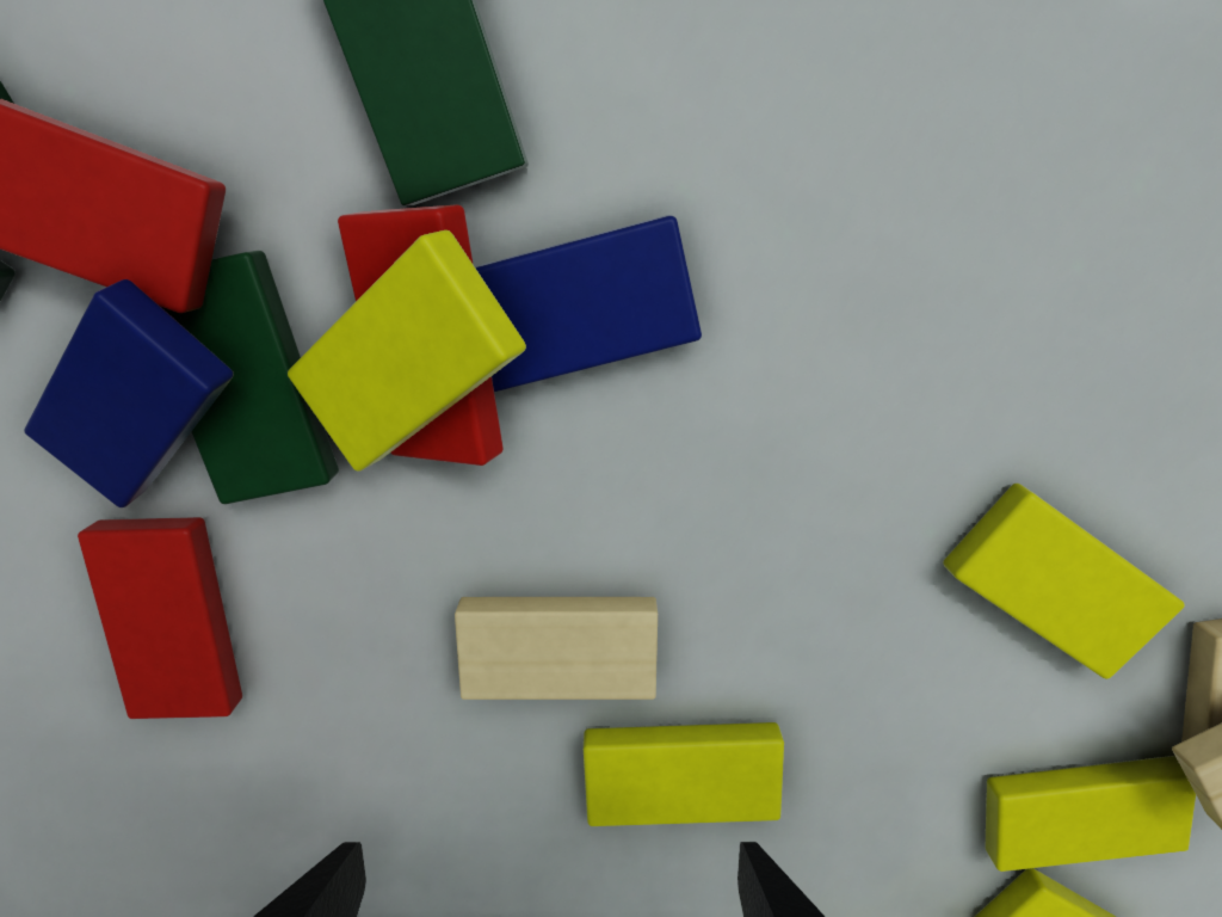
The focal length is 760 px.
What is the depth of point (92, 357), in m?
0.12
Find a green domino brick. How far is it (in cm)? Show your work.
Pixel: (421, 130)
Endpoints: (363, 104), (494, 60)
Span in the image = √((494 - 363)² + (104 - 60)²) = 138 px
Actual span ≈ 2.2 cm
Depth = focal length · actual span / span in the image = 760 · 2.2 / 138 = 12.1 cm
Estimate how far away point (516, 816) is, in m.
0.17
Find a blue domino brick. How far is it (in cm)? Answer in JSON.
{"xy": [105, 389], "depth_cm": 12.3}
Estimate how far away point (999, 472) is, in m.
0.15
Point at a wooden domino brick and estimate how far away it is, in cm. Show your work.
Pixel: (566, 629)
Endpoints: (457, 648), (657, 648)
Span in the image = 657 - 457 = 200 px
Actual span ≈ 4.0 cm
Depth = focal length · actual span / span in the image = 760 · 4.0 / 200 = 15.2 cm
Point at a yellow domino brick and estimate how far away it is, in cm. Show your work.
Pixel: (407, 348)
Endpoints: (361, 296), (446, 409)
Span in the image = √((446 - 361)² + (409 - 296)²) = 141 px
Actual span ≈ 2.1 cm
Depth = focal length · actual span / span in the image = 760 · 2.1 / 141 = 11.3 cm
